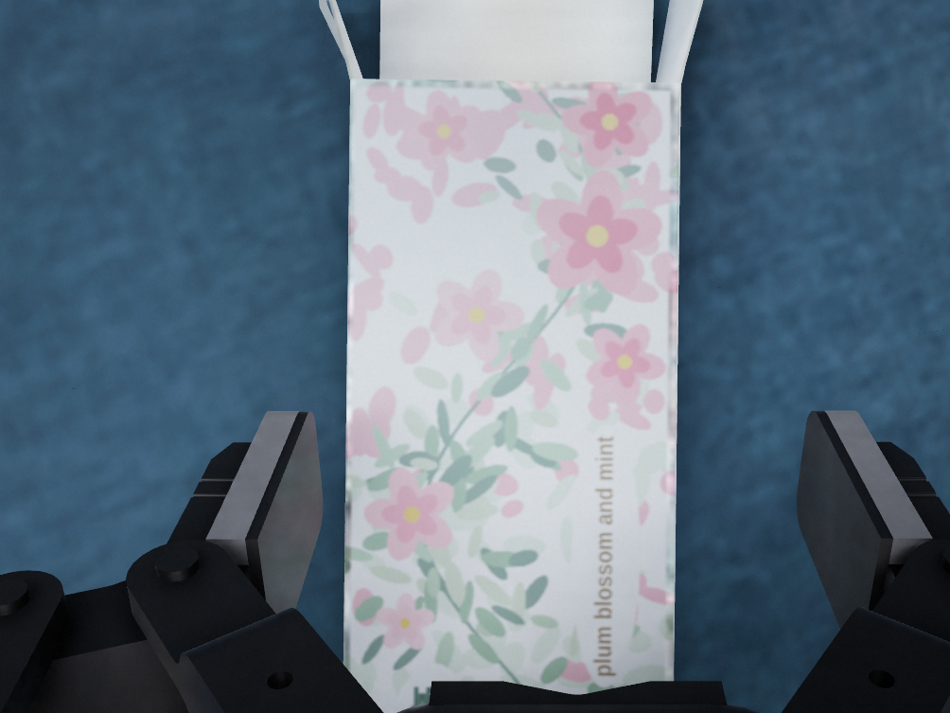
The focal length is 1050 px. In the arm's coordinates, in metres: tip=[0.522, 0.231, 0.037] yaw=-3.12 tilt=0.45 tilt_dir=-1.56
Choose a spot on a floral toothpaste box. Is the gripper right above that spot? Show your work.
Floral toothpaste box: pixel (517, 455)
Spot straight below the gripper: (557, 444)
Gap right in the picture ≈ -0.007 m
Gap up in the picture ≈ -0.002 m
Picture right, in the arm's axes = (cos(yaw), sin(yaw)) = (cos(-3.12), sin(-3.12)) = (-1.000, -0.022)
Picture up, in the arm's axes = (-sin(yaw), cos(yaw)) = (0.022, -1.000)
Move = gap right × picture right + gap up × picture up = -0.007 × (-1.000, -0.022) + (-0.002) × (0.022, -1.000) = (0.007, 0.002) m
Target = tip + move = (0.522, 0.231) + (0.007, 0.002) = (0.529, 0.233) m
Length of the move = √(0.007² + 0.002²) = 0.007 m
Lined up (within 0.02 m)? 0.007 < 0.02, so yes
